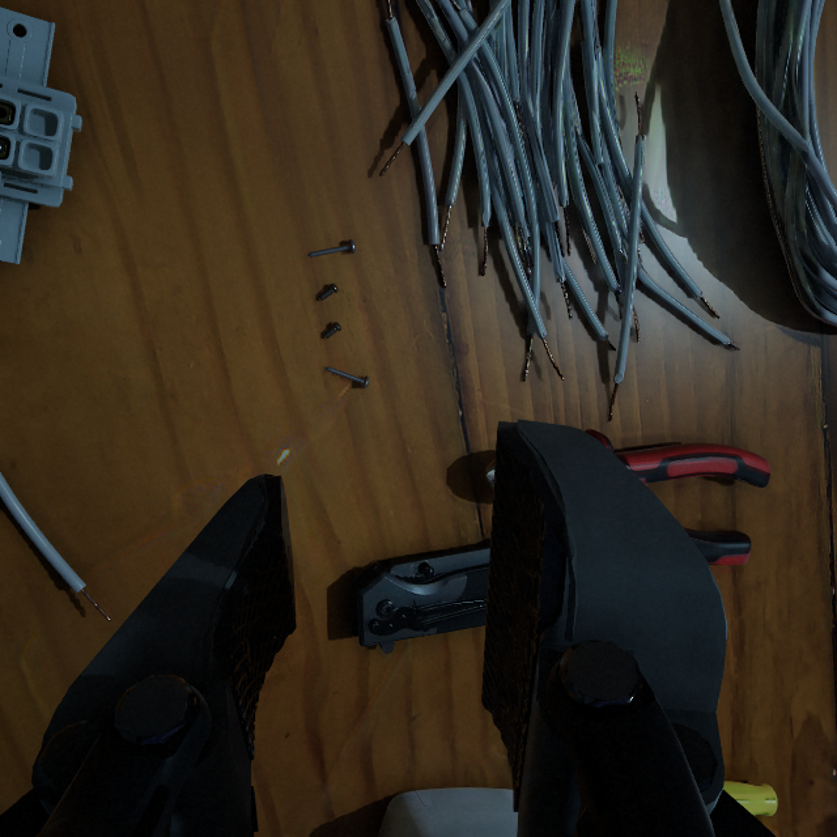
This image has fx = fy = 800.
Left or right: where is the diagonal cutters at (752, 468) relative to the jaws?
right
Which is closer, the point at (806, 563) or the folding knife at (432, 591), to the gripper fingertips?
the folding knife at (432, 591)
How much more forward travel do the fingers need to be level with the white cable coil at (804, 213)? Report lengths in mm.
226 mm
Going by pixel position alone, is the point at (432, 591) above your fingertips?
no
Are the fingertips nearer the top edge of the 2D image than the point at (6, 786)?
yes
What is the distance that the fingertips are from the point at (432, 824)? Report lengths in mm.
271 mm
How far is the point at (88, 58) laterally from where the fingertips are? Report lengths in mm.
left 107 mm
